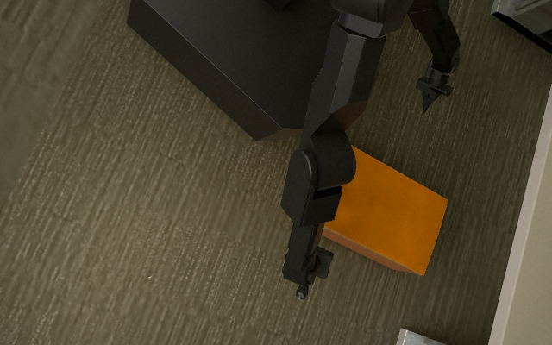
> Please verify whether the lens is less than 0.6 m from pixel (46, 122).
No.
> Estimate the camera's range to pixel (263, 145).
1.48 m.
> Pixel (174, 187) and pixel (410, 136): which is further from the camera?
Pixel (410, 136).
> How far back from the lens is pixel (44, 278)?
1.24 m.
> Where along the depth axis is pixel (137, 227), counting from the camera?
1.33 m.
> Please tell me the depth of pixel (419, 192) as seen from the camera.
1.48 m.
